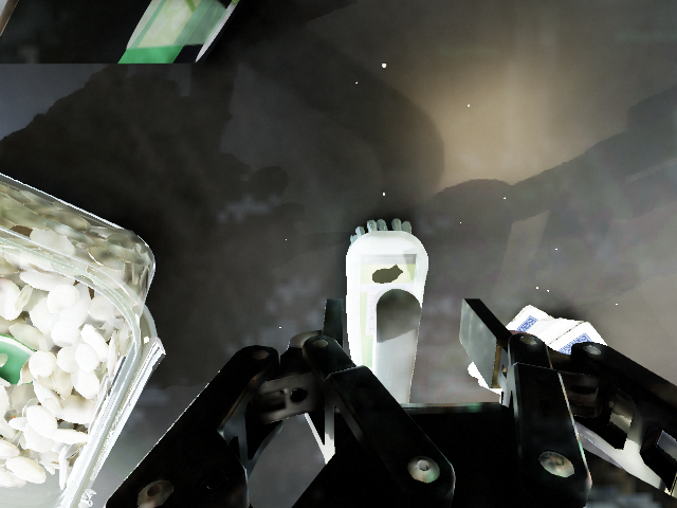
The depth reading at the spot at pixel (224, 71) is 16.4 centimetres.
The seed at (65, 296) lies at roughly 16.9 centimetres from the camera.
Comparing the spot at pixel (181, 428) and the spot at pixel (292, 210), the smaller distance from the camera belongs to the spot at pixel (181, 428).
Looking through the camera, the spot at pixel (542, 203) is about 19.4 centimetres away.
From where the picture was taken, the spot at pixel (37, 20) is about 6.4 centimetres away.
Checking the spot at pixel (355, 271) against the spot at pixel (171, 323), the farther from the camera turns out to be the spot at pixel (171, 323).
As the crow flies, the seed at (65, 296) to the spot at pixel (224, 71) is 12.2 centimetres.
